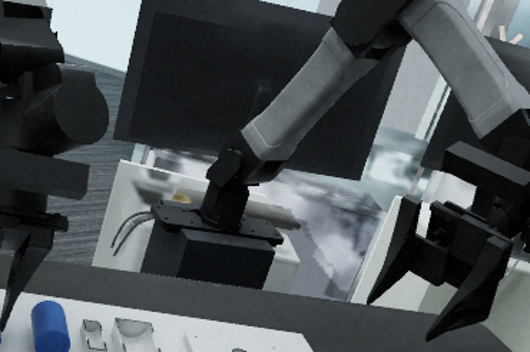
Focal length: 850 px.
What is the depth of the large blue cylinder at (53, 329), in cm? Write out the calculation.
Real size ≈ 3.2 cm
Endpoints: (33, 332), (67, 328)
Size in pixels = √((67 − 33)² + (332 − 328)²) = 34 px
Depth = focal length × real size / size in pixels = 850 × 3.2 / 34 = 80.0 cm
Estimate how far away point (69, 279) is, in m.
0.965
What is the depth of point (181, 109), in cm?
176.5
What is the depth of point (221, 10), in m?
1.708
